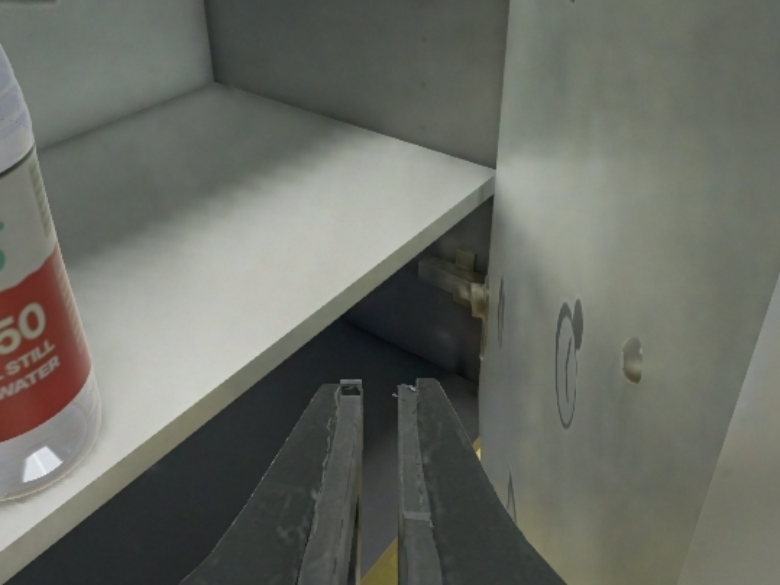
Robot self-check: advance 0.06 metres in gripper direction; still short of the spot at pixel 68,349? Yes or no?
Yes
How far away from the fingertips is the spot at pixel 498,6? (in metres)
0.378 metres
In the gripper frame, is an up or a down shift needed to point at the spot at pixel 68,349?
Down
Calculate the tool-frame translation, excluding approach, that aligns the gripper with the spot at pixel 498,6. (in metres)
0.062 metres right, 0.051 metres down
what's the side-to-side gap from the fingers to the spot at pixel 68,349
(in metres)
0.115 metres left
